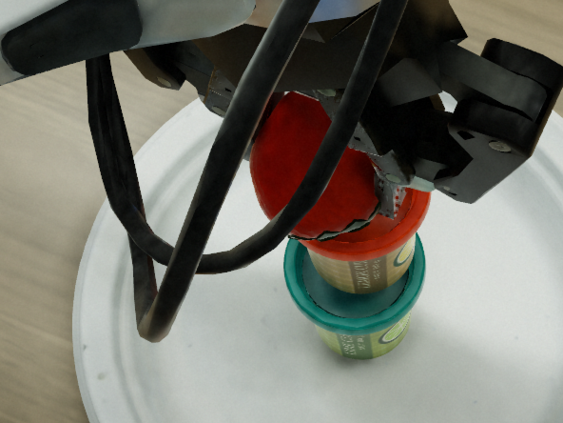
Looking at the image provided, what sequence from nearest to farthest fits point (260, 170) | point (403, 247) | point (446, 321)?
point (260, 170), point (403, 247), point (446, 321)

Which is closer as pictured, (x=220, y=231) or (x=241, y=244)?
(x=241, y=244)

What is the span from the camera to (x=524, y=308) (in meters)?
0.66

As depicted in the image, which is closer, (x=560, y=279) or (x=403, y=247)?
(x=403, y=247)

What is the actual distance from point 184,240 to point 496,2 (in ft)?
1.51

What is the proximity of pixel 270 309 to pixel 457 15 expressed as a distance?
14.8 cm

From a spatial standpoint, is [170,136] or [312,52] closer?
[312,52]

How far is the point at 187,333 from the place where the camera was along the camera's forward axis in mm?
670

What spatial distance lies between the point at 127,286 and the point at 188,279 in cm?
38.1

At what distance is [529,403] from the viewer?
0.65 m

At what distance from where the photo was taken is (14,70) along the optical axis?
36.5 centimetres

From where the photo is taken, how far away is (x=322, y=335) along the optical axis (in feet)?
2.13

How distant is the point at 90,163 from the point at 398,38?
0.31m

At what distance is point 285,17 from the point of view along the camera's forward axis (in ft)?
0.80

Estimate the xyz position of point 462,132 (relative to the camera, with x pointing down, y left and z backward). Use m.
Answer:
(-0.021, -0.047, -0.453)

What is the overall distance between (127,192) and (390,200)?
15.4 centimetres

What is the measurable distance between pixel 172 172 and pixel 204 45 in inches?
10.28

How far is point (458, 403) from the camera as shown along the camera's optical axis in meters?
0.65

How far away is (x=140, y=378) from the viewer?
0.65 metres

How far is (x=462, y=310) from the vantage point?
0.66 meters

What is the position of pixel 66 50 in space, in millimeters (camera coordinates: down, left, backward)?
(-34, 45, -364)

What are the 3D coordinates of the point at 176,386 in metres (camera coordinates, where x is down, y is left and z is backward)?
(0.067, 0.040, -0.663)

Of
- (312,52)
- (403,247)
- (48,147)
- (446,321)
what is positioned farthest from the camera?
(48,147)
